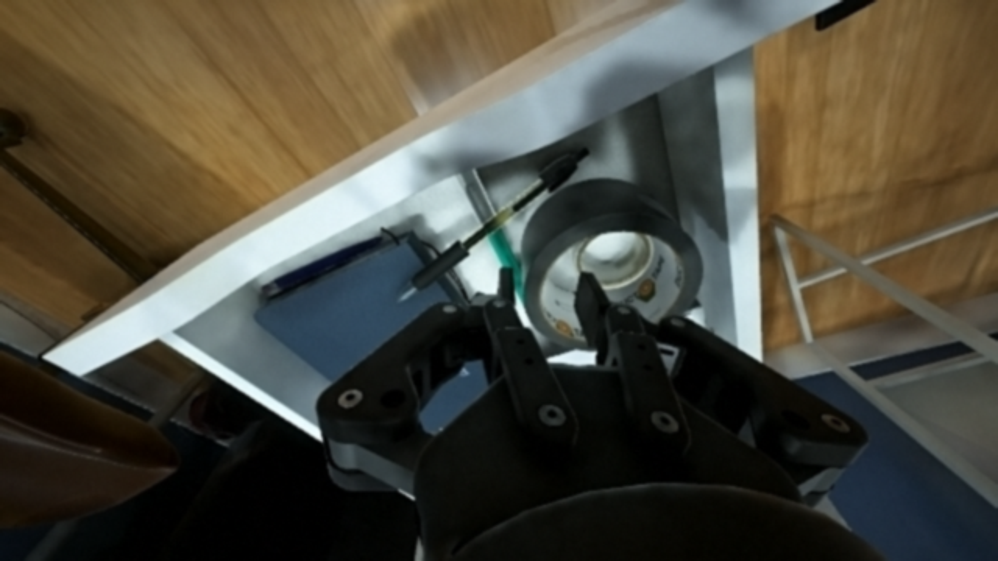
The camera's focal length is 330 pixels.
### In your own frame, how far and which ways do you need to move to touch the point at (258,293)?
left: 205 millimetres, down: 40 millimetres, forward: 66 millimetres

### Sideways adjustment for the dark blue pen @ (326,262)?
left: 140 millimetres

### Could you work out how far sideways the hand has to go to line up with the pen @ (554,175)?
right: 7 millimetres

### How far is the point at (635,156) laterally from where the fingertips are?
right: 55 millimetres

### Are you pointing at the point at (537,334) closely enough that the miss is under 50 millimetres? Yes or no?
no

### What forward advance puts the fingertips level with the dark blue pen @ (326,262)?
53 millimetres

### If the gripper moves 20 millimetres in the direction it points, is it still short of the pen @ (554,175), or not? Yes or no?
yes

